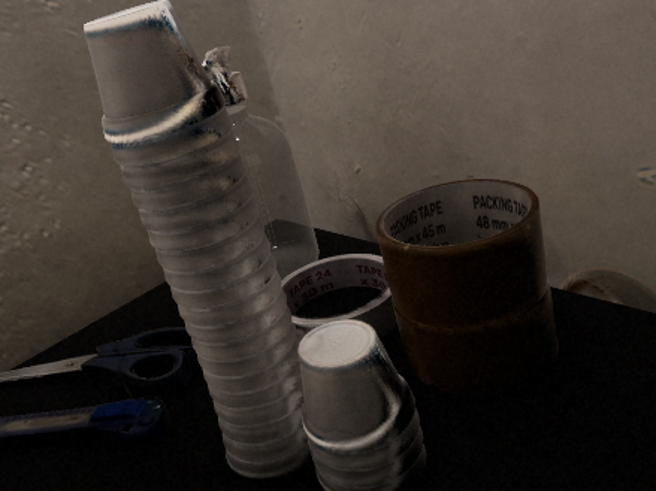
Looking through the camera, the brown tape roll located at (483, 226) is about 401 mm away.
Given the spot at pixel (0, 433) and the spot at pixel (608, 458), the farther one from the lens is the spot at pixel (0, 433).
In the depth comparison of the spot at pixel (541, 449) and the blue utility knife located at (96, 423), the closer one is the spot at pixel (541, 449).
